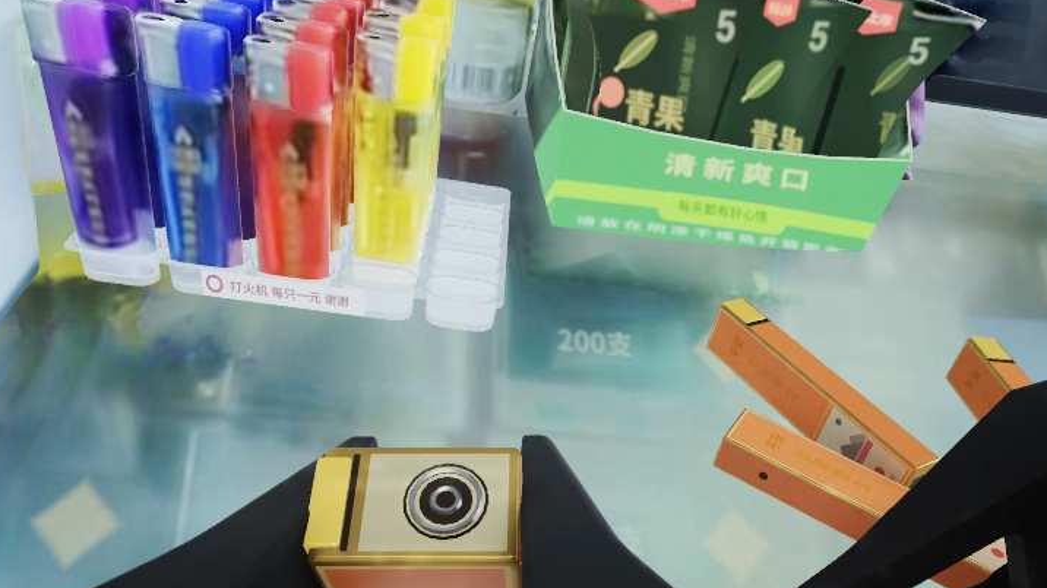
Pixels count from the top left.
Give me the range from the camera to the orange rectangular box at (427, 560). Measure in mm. Roughly 69 mm
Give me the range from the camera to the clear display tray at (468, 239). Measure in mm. Roughly 298 mm
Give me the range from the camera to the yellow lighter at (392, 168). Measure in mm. Roughly 252 mm
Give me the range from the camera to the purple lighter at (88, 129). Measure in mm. Roughly 227 mm
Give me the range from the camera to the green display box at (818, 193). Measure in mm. Roughly 334 mm
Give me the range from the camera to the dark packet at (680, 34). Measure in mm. Roughly 290 mm
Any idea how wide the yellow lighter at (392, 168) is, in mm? Roughly 22 mm
